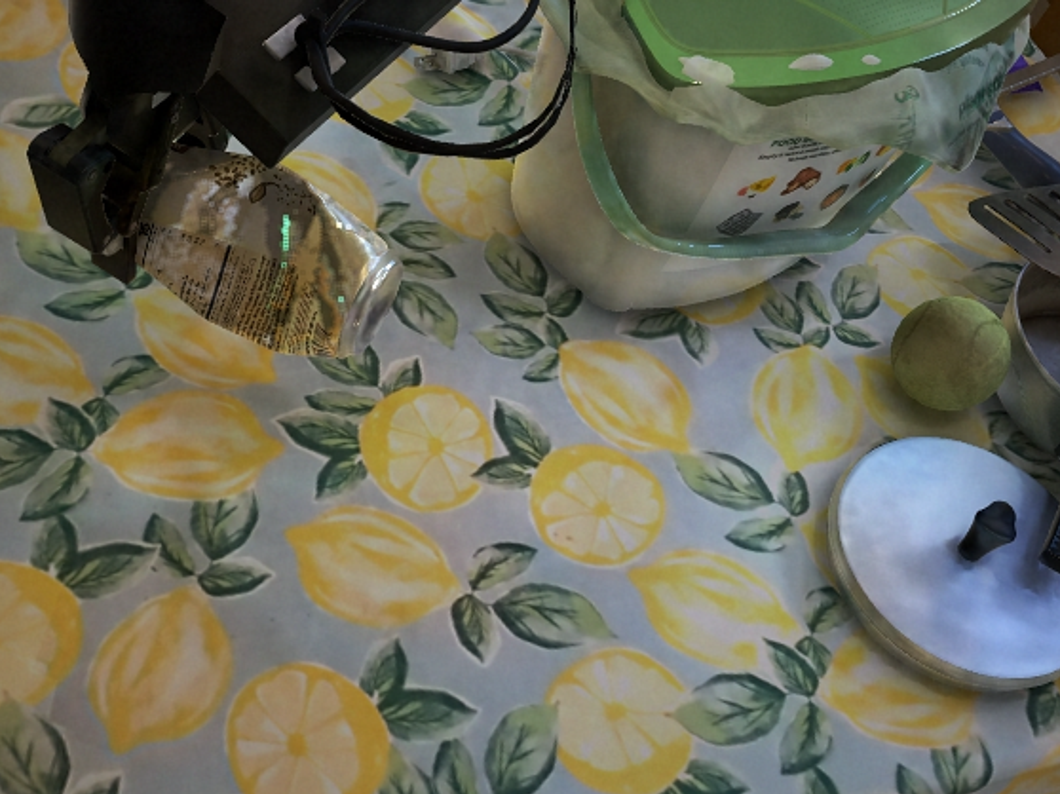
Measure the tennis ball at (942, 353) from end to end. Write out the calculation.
Actual span ≈ 6.5 cm
Edge pixels: (891, 353), (1010, 353)
Span in pixels = 1010 - 891 = 119 px
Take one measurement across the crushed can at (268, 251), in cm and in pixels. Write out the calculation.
Actual span ≈ 8.3 cm
Edge pixels: (231, 332), (303, 177)
Span in pixels = √((303 - 231)² + (332 - 177)²) = 171 px
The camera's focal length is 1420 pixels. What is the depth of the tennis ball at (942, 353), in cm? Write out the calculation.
Distance from the camera = focal length · actual span / span in pixels = 1420 · 6.5 / 119 = 77.6 cm
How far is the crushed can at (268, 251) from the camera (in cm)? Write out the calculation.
Distance from the camera = focal length · actual span / span in pixels = 1420 · 8.3 / 171 = 68.9 cm
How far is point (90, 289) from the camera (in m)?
0.782
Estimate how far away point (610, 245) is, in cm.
79.8
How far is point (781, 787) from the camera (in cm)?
68.8
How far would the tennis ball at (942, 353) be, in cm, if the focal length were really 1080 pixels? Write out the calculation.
Distance from the camera = focal length · actual span / span in pixels = 1080 · 6.5 / 119 = 59.0 cm
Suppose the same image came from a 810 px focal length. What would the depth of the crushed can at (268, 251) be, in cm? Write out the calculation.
Distance from the camera = focal length · actual span / span in pixels = 810 · 8.3 / 171 = 39.3 cm
